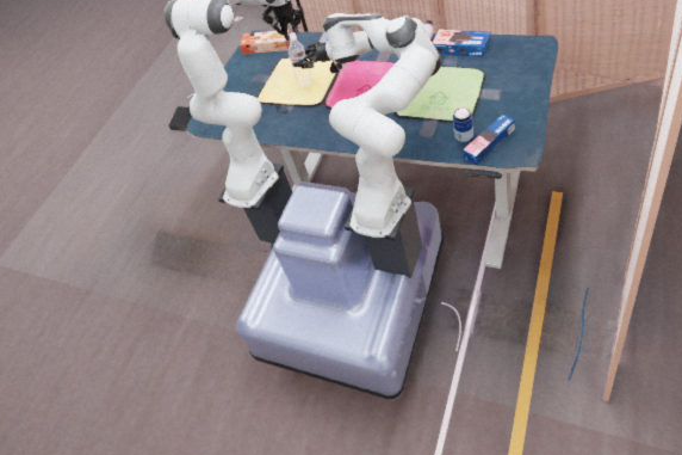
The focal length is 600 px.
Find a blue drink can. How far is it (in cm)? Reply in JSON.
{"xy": [466, 133], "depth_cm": 205.3}
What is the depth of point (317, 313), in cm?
217.1
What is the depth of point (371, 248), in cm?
212.6
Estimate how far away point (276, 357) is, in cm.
225.6
